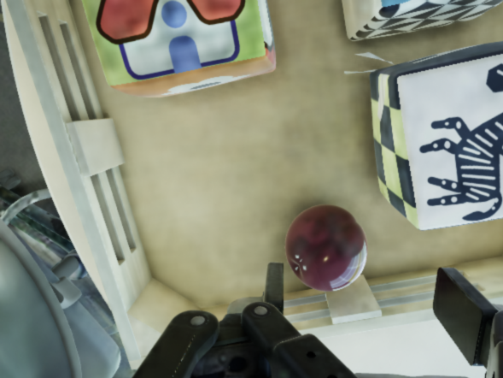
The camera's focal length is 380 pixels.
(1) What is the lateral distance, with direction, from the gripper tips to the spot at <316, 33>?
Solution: left by 1.2 cm
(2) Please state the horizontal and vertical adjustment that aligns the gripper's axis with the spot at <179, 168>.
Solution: left by 10.4 cm; up by 3.2 cm
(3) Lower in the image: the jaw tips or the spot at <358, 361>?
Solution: the spot at <358, 361>
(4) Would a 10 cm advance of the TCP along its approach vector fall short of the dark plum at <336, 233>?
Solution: no
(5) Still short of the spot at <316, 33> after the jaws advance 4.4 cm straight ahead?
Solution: yes
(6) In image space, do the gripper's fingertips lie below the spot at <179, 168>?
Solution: yes
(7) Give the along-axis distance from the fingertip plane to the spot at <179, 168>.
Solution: 10.1 cm
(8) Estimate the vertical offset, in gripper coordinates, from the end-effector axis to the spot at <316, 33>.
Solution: up by 11.8 cm
